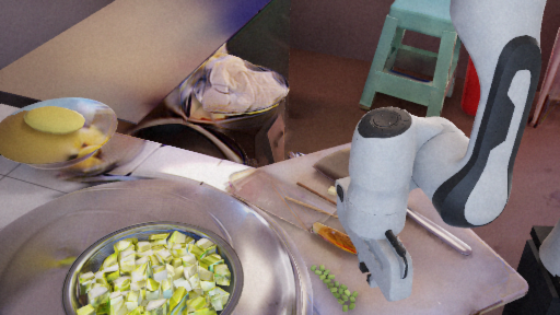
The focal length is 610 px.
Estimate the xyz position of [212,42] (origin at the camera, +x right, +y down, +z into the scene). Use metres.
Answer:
(-0.197, -0.339, 1.784)

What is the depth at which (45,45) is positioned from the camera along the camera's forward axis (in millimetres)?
1754

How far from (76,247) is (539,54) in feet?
2.417

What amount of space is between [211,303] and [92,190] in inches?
17.47

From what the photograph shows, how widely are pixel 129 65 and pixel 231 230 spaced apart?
0.803m

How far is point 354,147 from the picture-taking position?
2.671ft

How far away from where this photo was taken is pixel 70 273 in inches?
32.55

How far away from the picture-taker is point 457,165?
0.771m

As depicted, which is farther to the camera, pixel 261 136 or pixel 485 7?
pixel 261 136

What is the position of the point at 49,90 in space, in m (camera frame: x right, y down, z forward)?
(-0.584, -0.171, 1.542)

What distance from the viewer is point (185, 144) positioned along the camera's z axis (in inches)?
64.26

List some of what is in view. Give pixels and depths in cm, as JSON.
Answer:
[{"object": "yellow oval disc", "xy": [36, 117], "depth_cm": 125.9}, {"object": "cleaver", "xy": [272, 198], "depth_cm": 118.5}, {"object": "cloth", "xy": [235, 94], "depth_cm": 158.0}, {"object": "vegetable cube", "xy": [183, 237], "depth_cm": 90.3}, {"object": "green plastic stool", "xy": [427, 14], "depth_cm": 242.1}]

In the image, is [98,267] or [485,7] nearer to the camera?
[485,7]

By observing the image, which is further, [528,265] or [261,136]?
[261,136]

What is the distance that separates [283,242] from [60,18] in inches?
45.42

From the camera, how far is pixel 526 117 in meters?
0.741

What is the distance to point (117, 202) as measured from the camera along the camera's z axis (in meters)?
1.074

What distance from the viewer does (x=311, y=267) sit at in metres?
1.036
